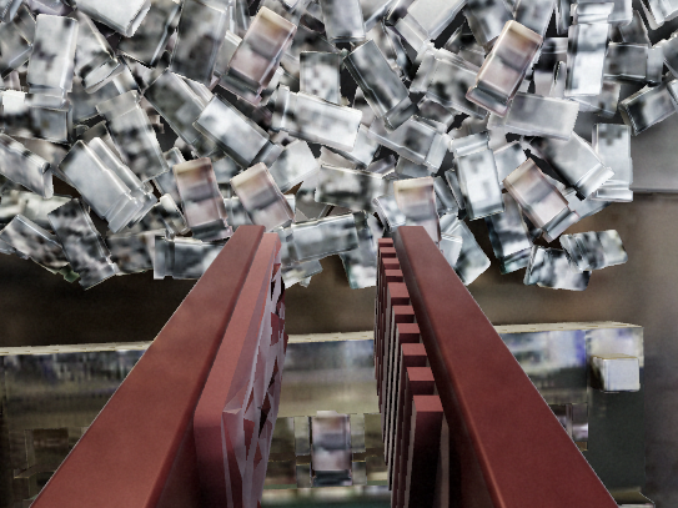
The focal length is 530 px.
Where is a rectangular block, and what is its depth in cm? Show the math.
Pixel: (242, 71)
Edges: (236, 95), (282, 16)
Span in pixels = sqrt((282 - 236)**2 + (95 - 16)**2) = 91 px
Actual span ~ 1.8 cm
Depth = focal length * actual span / span in pixels = 530 * 1.8 / 91 = 10.5 cm
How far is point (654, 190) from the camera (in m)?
0.12
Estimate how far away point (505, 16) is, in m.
0.11
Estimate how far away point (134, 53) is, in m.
0.10
